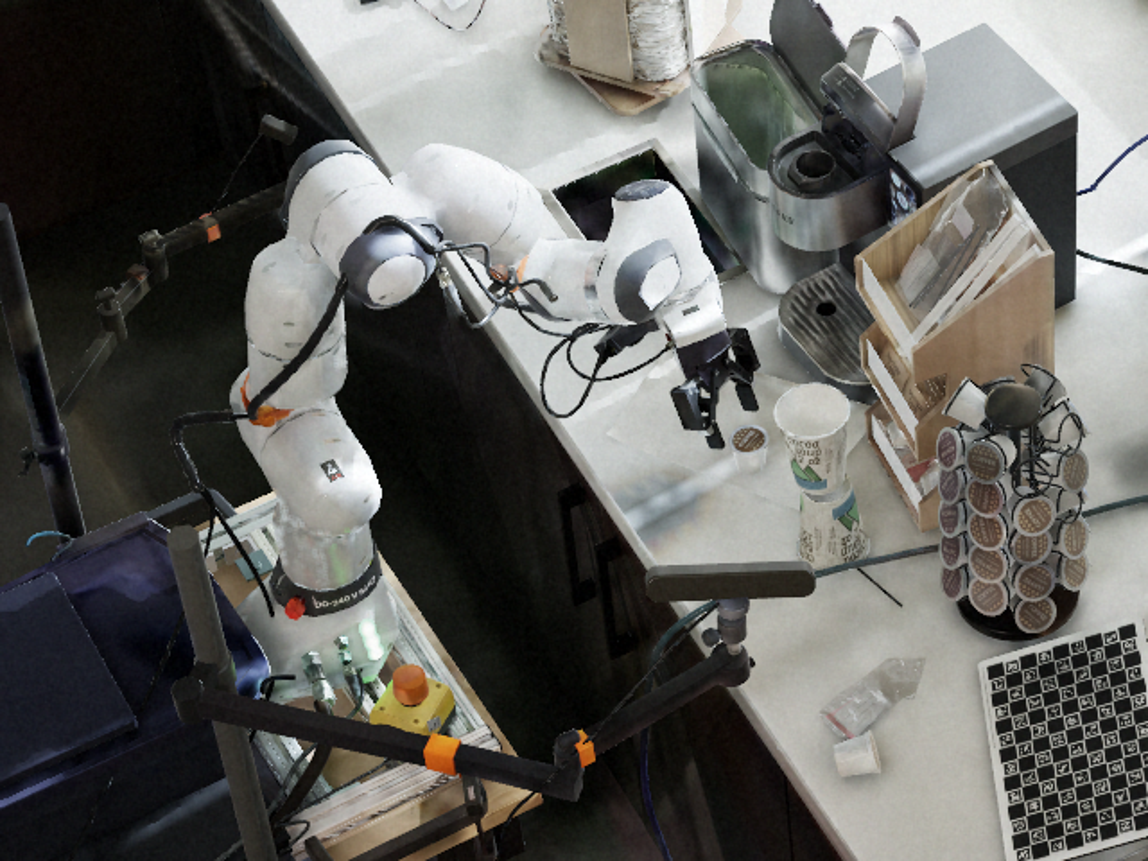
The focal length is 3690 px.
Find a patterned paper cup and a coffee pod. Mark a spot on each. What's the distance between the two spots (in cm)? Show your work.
Patterned paper cup: at (818, 470), depth ≈ 430.3 cm
Coffee pod: at (752, 438), depth ≈ 450.2 cm
Offset in the image plane ≈ 7.7 cm
Depth offset = 450.2 - 430.3 = 19.9 cm
Straight-line distance = sqrt(offset in the image plane^2 + depth offset^2) = sqrt(7.7^2 + 19.9^2) = 21.3 cm
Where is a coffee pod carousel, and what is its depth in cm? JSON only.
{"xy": [1014, 404], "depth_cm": 410.5}
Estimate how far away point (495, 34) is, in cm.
511.2
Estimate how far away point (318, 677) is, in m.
4.400
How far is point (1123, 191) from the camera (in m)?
4.788
